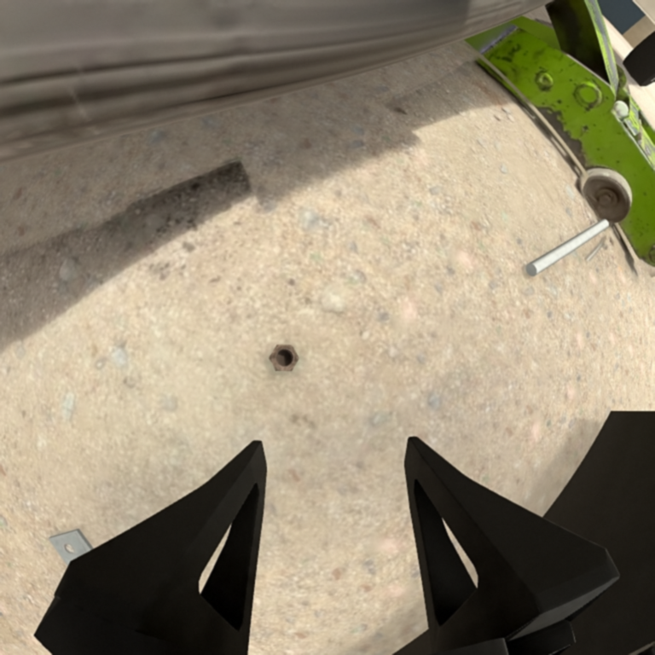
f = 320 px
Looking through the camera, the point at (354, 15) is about 11 centimeters away.
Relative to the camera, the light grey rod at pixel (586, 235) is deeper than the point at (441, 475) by 26 centimeters.
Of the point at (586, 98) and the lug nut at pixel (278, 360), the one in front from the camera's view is the lug nut at pixel (278, 360).
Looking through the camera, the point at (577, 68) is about 27 centimeters away.
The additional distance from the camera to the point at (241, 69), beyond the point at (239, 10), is 3 centimeters.
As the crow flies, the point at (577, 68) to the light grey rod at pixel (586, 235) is 28 centimeters.
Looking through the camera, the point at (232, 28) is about 9 centimeters away.
